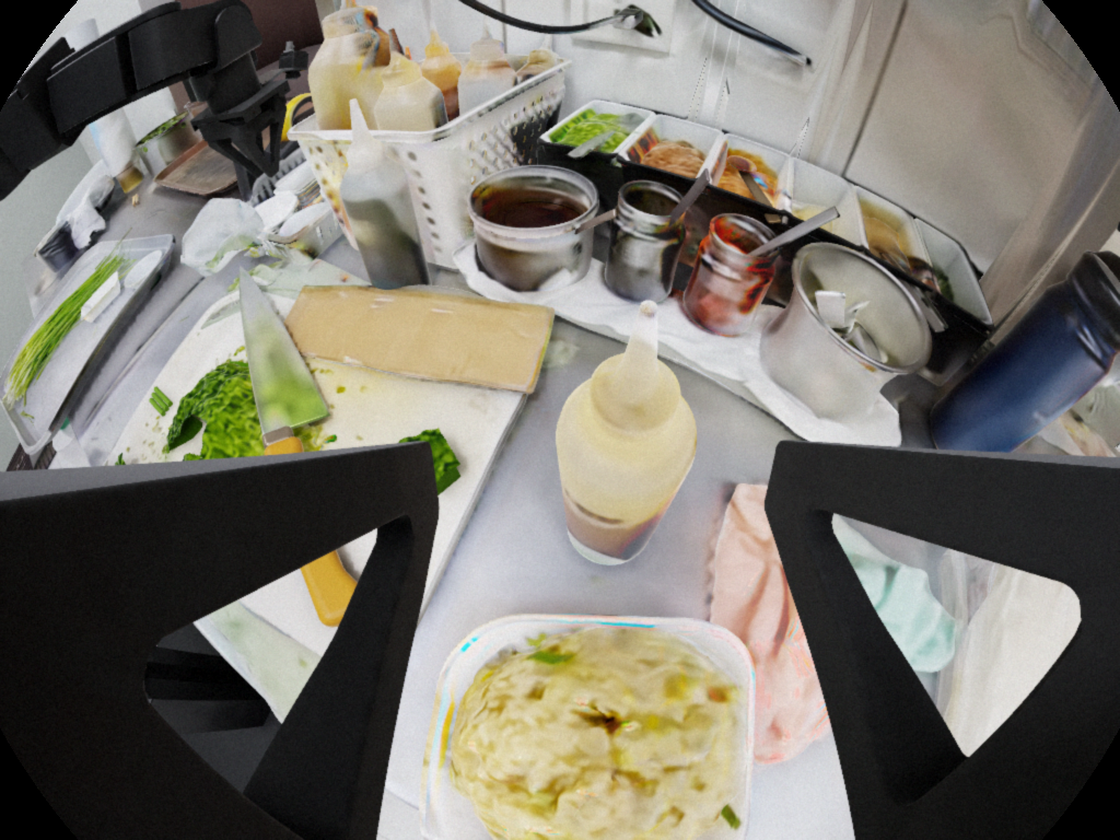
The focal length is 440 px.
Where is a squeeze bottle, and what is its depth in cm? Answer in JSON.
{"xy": [601, 439], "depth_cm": 13.8}
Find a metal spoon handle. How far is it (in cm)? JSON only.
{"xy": [813, 221], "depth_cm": 25.4}
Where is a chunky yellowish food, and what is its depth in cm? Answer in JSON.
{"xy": [588, 758], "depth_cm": 14.5}
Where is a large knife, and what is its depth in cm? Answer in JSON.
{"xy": [273, 366], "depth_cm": 28.8}
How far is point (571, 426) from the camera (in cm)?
14.9
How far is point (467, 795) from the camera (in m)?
0.15
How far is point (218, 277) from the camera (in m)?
0.39
